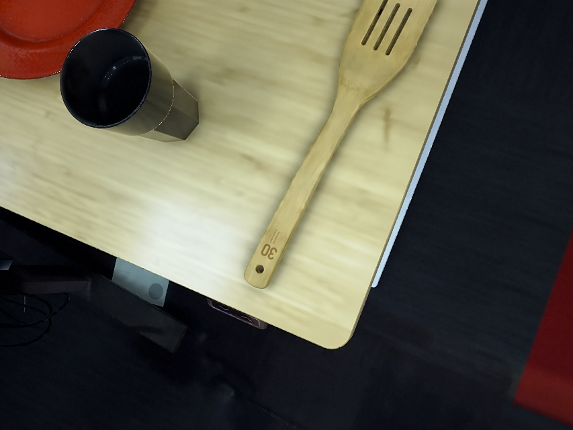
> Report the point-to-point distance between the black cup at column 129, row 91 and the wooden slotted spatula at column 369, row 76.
Measured point to point, the black cup at column 129, row 91 and the wooden slotted spatula at column 369, row 76 are 0.21 m apart.
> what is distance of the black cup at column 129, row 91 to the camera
The picture puts the black cup at column 129, row 91 at a depth of 0.55 m.
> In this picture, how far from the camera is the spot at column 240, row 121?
The picture puts the spot at column 240, row 121 at a depth of 0.57 m.
